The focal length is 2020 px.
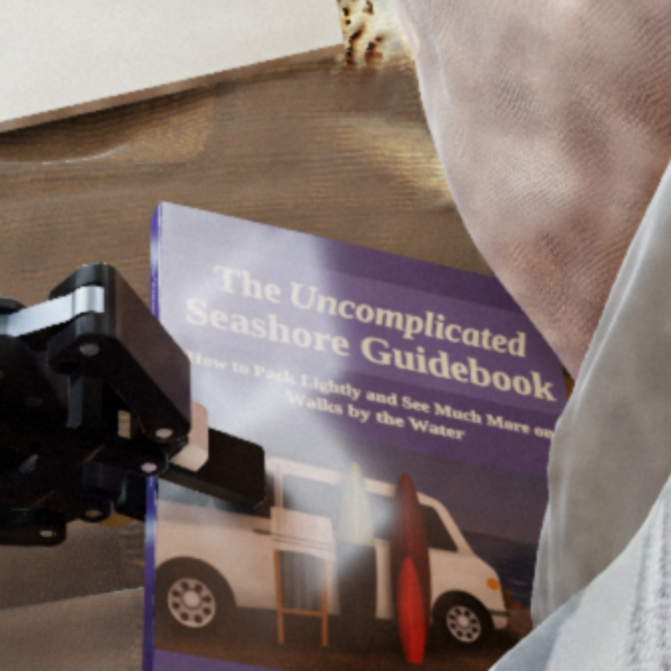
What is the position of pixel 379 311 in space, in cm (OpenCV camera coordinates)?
(1.5, -0.8, 71.5)

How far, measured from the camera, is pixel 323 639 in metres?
0.624

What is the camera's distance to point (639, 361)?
17.35 inches

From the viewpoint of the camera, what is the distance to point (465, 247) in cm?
78.5

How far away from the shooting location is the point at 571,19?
0.612 meters

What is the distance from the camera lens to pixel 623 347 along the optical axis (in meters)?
0.453

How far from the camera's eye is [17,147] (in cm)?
86.1

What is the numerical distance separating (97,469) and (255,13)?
29.3 centimetres

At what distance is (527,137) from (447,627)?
16.0 cm

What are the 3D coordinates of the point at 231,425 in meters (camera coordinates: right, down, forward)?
(-0.034, 0.029, 0.659)

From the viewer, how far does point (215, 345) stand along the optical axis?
67.7 centimetres

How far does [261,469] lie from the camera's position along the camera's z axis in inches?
25.40

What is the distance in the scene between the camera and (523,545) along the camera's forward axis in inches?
26.66

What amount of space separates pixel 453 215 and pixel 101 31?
0.188 meters

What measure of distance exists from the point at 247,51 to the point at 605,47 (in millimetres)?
276

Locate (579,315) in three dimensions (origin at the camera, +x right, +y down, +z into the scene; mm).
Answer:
(79, -7, 671)
